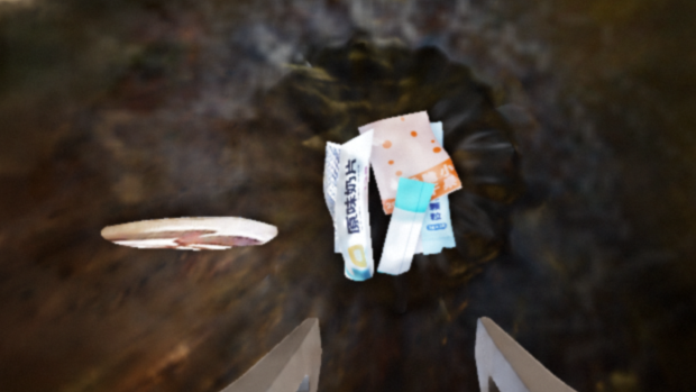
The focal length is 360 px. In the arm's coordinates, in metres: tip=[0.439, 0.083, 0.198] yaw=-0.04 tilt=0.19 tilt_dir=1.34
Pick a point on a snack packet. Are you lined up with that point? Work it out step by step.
Snack packet: at (414, 149)
Spot straight below the gripper: (389, 201)
Offset right in the picture ≈ 0.017 m
Offset up in the picture ≈ 0.039 m
Picture right, in the arm's axes = (cos(yaw), sin(yaw)) = (cos(-0.04), sin(-0.04)) = (0.999, -0.040)
Picture up, in the arm's axes = (-sin(yaw), cos(yaw)) = (0.040, 0.999)
Move = offset right * picture right + offset up * picture up = 0.017 * (0.999, -0.040) + 0.039 * (0.040, 0.999) = (0.019, 0.038) m
Target = tip + move = (0.439, 0.083) + (0.019, 0.038) = (0.458, 0.121) m
Distance to move = sqrt(0.019^2 + 0.038^2) = 0.042 m
Lined up (within 0.02 m)? 0.042 >= 0.02, so no
